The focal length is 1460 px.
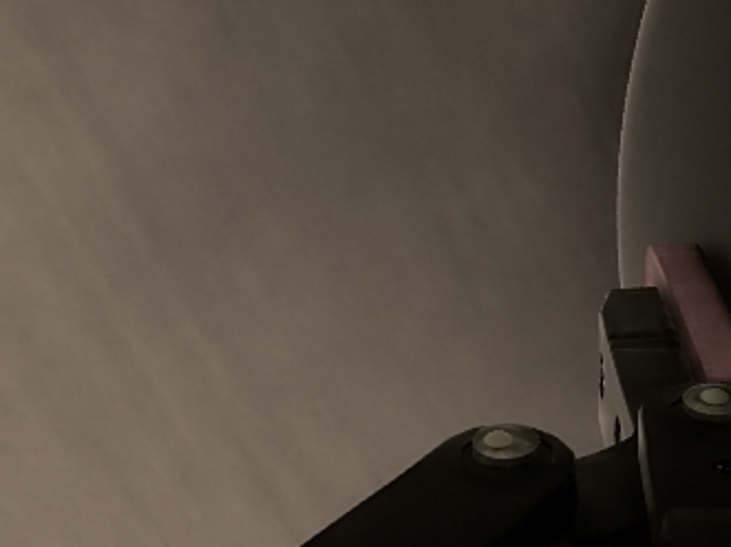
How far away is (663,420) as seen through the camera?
12.3cm

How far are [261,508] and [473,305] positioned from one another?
0.06 metres

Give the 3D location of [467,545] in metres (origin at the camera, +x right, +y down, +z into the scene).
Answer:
(0.007, 0.020, 0.108)

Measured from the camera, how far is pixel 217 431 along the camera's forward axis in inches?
10.81

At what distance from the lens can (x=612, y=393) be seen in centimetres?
14.6

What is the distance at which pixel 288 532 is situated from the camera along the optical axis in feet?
0.93

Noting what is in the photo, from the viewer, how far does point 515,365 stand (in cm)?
26.9

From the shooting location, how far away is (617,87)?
24.7cm

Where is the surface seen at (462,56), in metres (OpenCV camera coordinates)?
(0.016, -0.037, 0.245)

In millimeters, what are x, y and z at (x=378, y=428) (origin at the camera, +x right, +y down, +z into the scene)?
(2, 29, 274)

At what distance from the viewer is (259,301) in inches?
10.39

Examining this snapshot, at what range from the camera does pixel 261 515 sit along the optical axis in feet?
0.93

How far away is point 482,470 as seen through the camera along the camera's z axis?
0.386 feet

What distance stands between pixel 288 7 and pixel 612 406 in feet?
0.39
